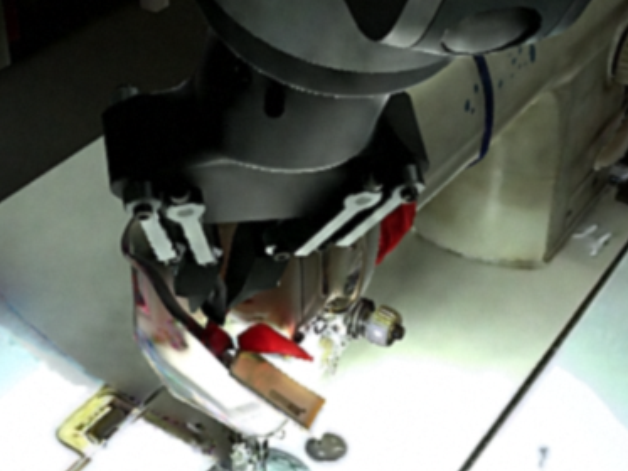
Prompt: Measure the straight-line distance from the sewing machine stitch dial @ (627, 46) to the spot at (463, 438). [millimetres]
Response: I get 291 mm.

Prompt: From where the camera stands, is the sewing machine stitch dial @ (627, 46) or the spot at (292, 290) closer?
Response: Closer: the spot at (292, 290)

Prompt: distance from the spot at (290, 451) to the spot at (386, 330) in millimetres?
Response: roughly 140 mm

Prompt: Note to self: check how much farther the spot at (477, 291) is from the camera than the spot at (386, 330). [millimetres]
Response: Around 225 mm, I think.

Prompt: Give the depth of the spot at (463, 438) relative to the camera. [millimetres]
Response: Somewhere near 673 mm.

Prompt: What distance separates the spot at (428, 300) from the camera in millimetres?
Response: I'd say 771 mm.

Prompt: closer to camera: the spot at (290, 451) or the spot at (517, 37)?
Response: The spot at (517, 37), it seems.

Prompt: Tell me the distance between the spot at (517, 37) and the spot at (292, 290). [millimetres]
Response: It comes to 319 mm.

